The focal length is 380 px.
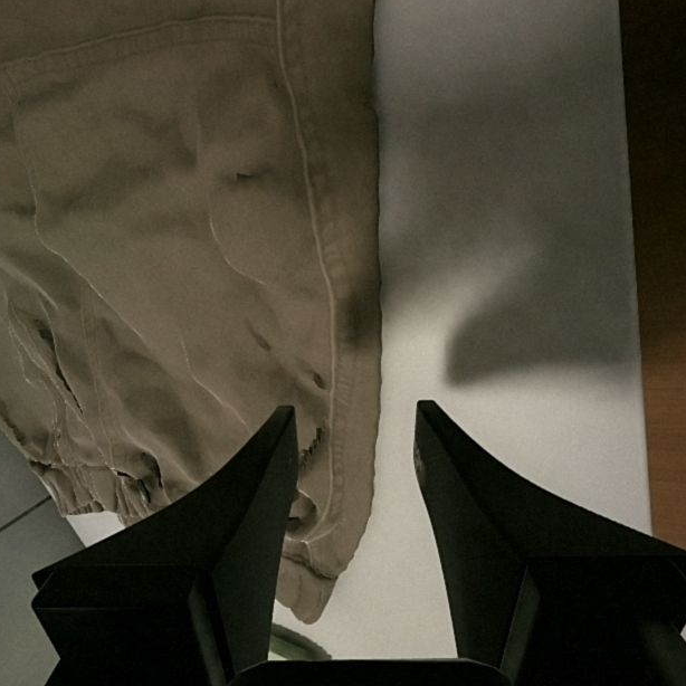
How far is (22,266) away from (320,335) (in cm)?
19.3

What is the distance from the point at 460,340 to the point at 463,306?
0.012m

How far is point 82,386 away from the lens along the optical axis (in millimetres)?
227

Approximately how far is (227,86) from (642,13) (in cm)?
74.4

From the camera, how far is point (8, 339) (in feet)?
1.012

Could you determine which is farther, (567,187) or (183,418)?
(183,418)

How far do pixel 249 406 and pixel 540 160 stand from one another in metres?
0.140

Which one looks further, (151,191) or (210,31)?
(151,191)

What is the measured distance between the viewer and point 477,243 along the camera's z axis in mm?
111

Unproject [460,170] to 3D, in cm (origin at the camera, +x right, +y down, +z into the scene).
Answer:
(3.3, -4.8, 10.5)

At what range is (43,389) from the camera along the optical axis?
1.041 ft

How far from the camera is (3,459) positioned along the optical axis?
43.6 cm

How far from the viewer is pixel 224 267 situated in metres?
0.148

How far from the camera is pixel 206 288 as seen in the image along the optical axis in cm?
15.7

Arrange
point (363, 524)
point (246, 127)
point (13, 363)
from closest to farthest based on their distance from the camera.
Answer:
point (246, 127) → point (363, 524) → point (13, 363)

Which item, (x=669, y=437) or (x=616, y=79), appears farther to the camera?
(x=669, y=437)

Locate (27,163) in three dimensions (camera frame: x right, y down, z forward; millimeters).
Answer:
(-146, -83, 179)

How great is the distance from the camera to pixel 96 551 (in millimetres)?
54

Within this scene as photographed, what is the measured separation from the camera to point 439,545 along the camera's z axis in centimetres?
9.5

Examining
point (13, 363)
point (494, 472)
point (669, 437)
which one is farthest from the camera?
point (669, 437)

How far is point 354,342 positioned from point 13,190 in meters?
0.191

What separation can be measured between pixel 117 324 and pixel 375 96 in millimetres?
181

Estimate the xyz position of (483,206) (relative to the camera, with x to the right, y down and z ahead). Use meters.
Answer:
(0.039, -0.038, 0.106)
